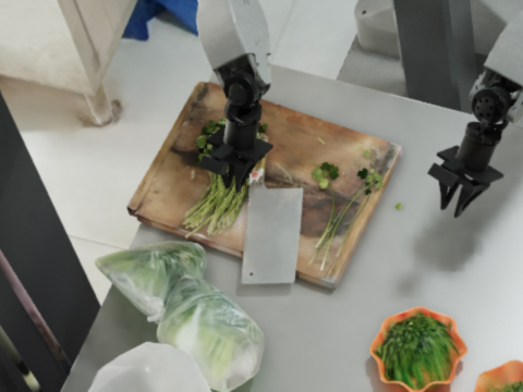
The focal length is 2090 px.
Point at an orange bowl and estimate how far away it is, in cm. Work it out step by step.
Position in the image: (441, 317)
Edge pixels: (378, 365), (459, 335)
Size in the image = sqrt((459 - 378)**2 + (365 - 335)**2) = 86 px
True size ~ 14.8 cm
Depth = focal length * true size / size in the image = 2090 * 14.8 / 86 = 359.7 cm
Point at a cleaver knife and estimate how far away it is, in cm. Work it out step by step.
Position in the image: (280, 222)
Edge pixels: (247, 218), (300, 222)
Size in the image = sqrt((300 - 247)**2 + (222 - 218)**2) = 53 px
True size ~ 9.7 cm
Depth = focal length * true size / size in the image = 2090 * 9.7 / 53 = 382.5 cm
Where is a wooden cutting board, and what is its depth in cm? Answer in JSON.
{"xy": [282, 162], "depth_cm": 381.6}
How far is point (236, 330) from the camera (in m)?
3.589
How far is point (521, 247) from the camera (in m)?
3.678
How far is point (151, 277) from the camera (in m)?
3.607
